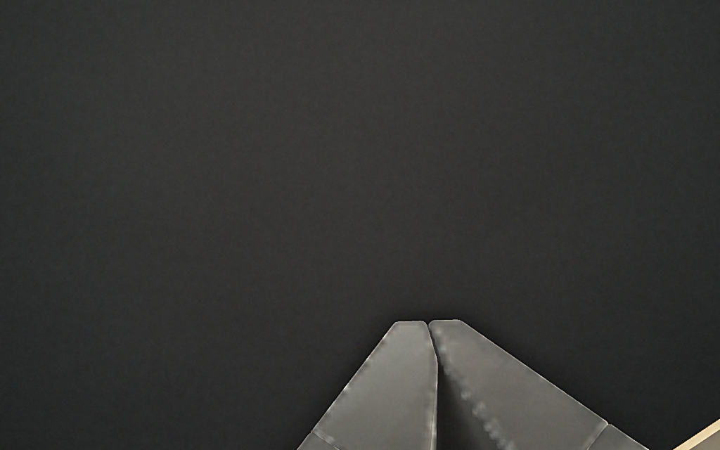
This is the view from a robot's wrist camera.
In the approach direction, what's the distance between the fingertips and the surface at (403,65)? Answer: 1.7 cm.
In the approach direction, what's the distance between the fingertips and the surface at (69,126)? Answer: 1.4 cm.
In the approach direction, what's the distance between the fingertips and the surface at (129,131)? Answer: 1.4 cm.
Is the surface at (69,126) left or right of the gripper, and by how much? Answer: Left: 4.6 cm.
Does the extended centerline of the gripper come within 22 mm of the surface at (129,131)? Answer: No.
